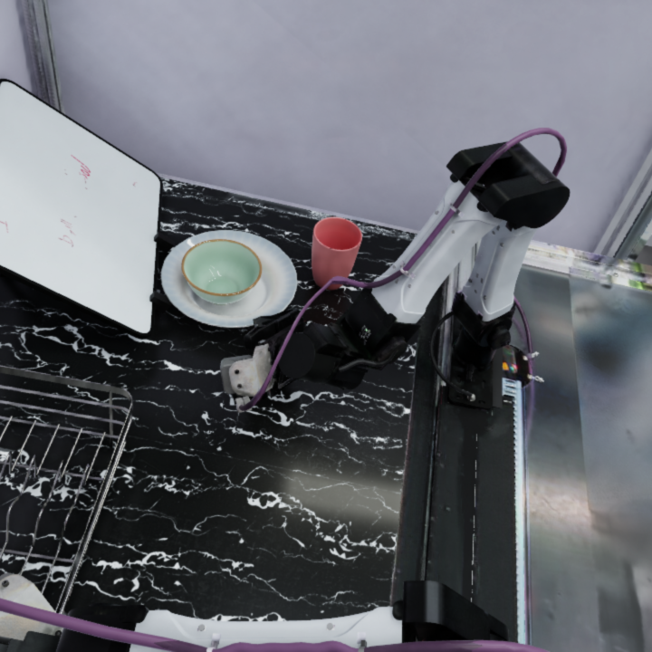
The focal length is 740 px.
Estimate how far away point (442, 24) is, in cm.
114.3
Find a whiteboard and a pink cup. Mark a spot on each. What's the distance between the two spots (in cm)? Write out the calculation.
Whiteboard: pixel (63, 211), depth ≈ 107.3 cm
Pink cup: pixel (336, 260), depth ≈ 116.7 cm
Difference across the image ≈ 39.6 cm
Depth difference = 116.7 - 107.3 = 9.4 cm
Straight-line distance = sqrt(difference across the image^2 + depth difference^2) = sqrt(39.6^2 + 9.4^2) = 40.7 cm
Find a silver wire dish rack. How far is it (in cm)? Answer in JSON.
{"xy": [88, 535], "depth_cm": 81.5}
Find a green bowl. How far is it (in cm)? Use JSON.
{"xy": [216, 267], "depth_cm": 118.7}
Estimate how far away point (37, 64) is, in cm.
123.1
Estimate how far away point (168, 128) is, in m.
1.341
